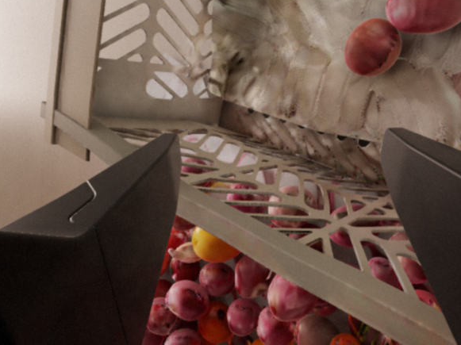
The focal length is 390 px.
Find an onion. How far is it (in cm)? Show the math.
Pixel: (374, 53)
Opposite edges: (353, 29), (391, 66)
Apparent size = sqrt((391 - 353)^2 + (66 - 29)^2) = 53 px
Actual size ≈ 4.0 cm
Distance from the camera = focal length * actual size / apparent size = 390 * 4.0 / 53 = 29.4 cm
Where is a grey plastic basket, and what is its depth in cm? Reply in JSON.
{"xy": [109, 103], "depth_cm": 32.2}
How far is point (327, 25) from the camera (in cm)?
34.9
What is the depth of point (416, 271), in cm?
28.0
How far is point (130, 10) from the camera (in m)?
0.542
